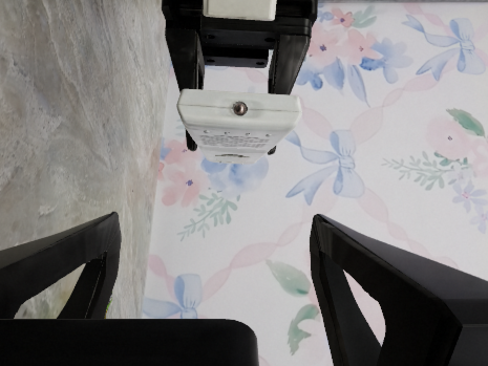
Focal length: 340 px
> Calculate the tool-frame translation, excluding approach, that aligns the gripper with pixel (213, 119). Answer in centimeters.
left 0.1 cm, up 4.1 cm
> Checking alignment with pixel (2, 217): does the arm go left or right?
left
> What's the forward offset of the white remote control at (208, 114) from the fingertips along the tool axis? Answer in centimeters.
1.5 cm
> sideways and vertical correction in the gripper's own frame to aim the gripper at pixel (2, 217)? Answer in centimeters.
left 15.3 cm, down 5.1 cm
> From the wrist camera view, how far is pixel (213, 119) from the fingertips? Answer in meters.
0.043 m
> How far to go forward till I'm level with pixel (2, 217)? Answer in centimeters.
8.9 cm
